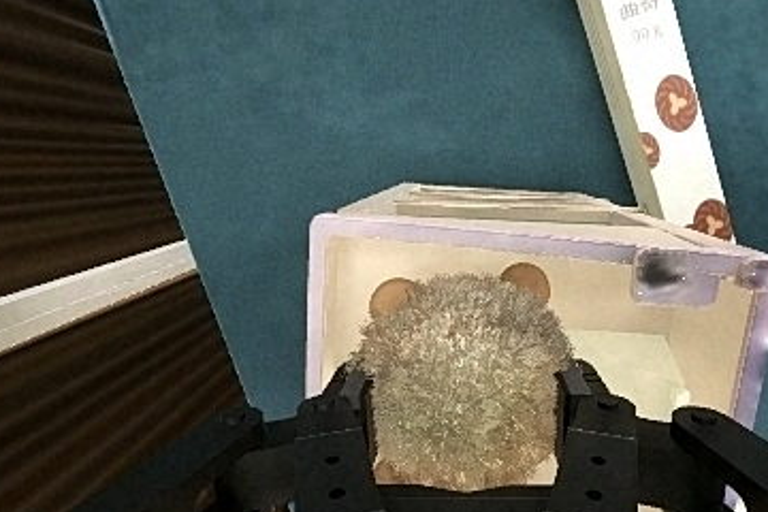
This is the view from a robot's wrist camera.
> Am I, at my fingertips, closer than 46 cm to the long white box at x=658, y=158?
yes
